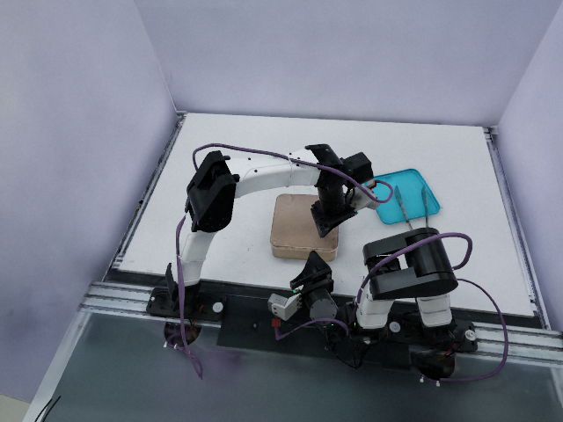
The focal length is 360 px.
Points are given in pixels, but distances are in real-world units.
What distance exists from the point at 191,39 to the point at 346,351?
3.508 ft

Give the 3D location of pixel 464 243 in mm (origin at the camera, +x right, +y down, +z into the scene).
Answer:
(516, 90, 1019)

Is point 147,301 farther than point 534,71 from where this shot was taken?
No

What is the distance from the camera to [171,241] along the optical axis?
1086 mm

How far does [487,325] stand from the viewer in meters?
0.881

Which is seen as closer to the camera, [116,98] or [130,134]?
[116,98]

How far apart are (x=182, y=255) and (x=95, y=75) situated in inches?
23.08

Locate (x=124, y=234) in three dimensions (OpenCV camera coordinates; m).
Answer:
(-0.505, 0.075, 1.165)

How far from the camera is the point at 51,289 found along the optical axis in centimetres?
87.6

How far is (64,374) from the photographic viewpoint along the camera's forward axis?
87.3cm

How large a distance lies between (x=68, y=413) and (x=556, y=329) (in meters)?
1.176

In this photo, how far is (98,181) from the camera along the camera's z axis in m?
1.023

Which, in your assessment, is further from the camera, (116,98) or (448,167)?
(448,167)

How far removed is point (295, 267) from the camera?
100.7cm

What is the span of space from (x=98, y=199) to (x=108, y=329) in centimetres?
35.9

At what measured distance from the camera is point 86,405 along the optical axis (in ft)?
2.716

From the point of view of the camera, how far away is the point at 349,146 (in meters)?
1.280
